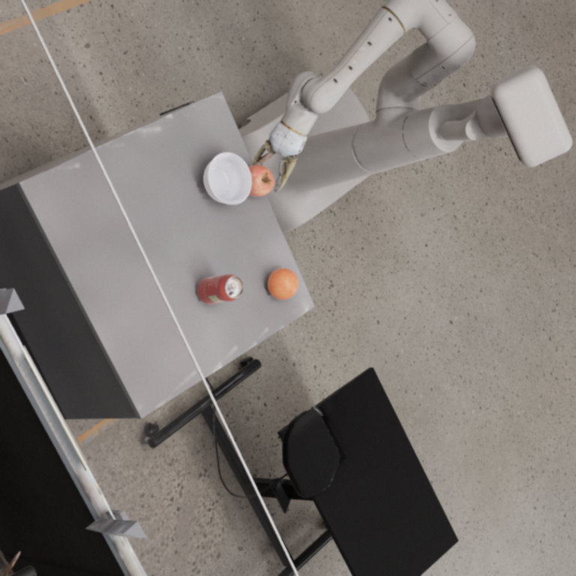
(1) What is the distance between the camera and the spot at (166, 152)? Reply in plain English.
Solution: Around 2.76m.
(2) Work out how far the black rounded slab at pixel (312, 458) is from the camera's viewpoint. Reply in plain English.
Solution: 3.21m, roughly.
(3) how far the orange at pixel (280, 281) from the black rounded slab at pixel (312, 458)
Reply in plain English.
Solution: Roughly 0.62m.
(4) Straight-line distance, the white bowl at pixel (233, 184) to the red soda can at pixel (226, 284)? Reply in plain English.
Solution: Somewhere around 0.30m.
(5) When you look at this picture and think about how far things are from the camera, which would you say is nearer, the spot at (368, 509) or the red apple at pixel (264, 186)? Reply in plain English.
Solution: The nearer one is the red apple at pixel (264, 186).
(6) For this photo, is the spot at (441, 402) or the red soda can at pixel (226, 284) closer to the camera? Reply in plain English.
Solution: Pretty sure it's the red soda can at pixel (226, 284).
